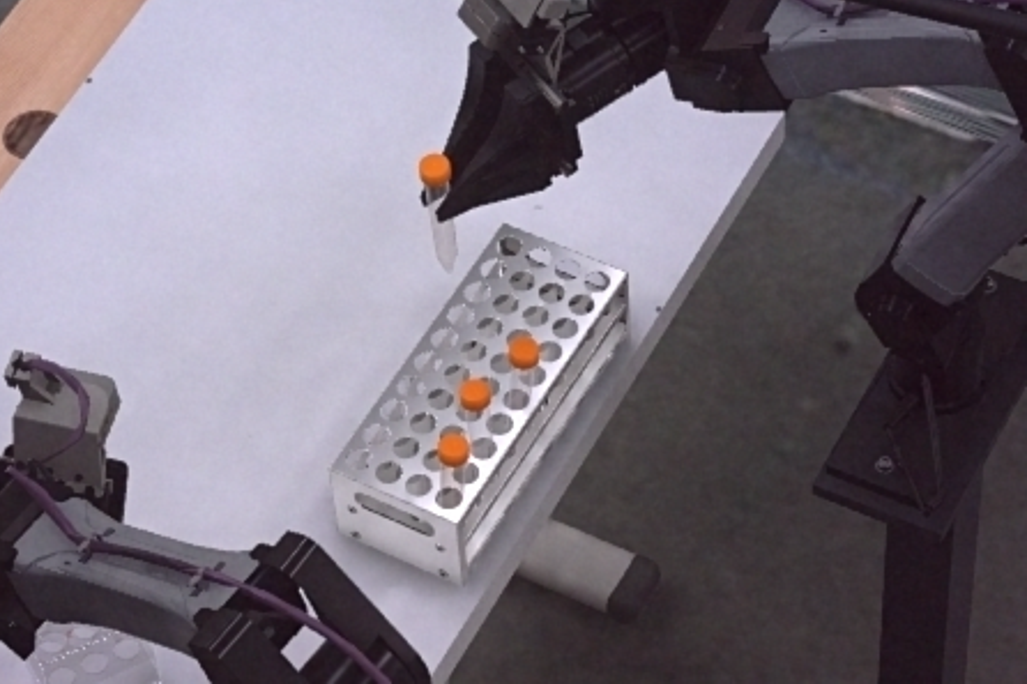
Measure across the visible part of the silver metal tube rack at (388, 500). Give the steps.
Physical size ≈ 11.9 cm
Edges: (410, 353), (549, 446)
Size in the image = sqrt((549 - 410)^2 + (446 - 353)^2) = 167 px
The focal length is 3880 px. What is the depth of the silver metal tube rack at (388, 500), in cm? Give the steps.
Distance from the camera = focal length * physical size / size in the image = 3880 * 11.9 / 167 = 276.5 cm
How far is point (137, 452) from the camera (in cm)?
275.1
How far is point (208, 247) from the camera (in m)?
2.865
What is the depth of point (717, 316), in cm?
363.5
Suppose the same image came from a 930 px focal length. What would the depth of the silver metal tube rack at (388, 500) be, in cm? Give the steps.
Distance from the camera = focal length * physical size / size in the image = 930 * 11.9 / 167 = 66.3 cm
